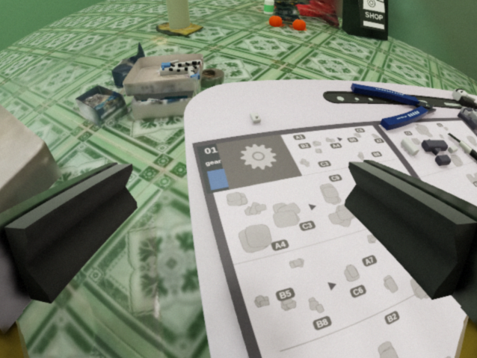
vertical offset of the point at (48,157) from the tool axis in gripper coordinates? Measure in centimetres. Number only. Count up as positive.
-1.2
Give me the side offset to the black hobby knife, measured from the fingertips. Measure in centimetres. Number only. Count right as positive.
+26.0
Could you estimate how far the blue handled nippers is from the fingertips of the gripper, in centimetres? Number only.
28.2
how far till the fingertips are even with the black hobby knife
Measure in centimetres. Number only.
12.2
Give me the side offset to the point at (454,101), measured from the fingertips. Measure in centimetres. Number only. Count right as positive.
+34.5
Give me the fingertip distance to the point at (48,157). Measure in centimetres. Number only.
31.7
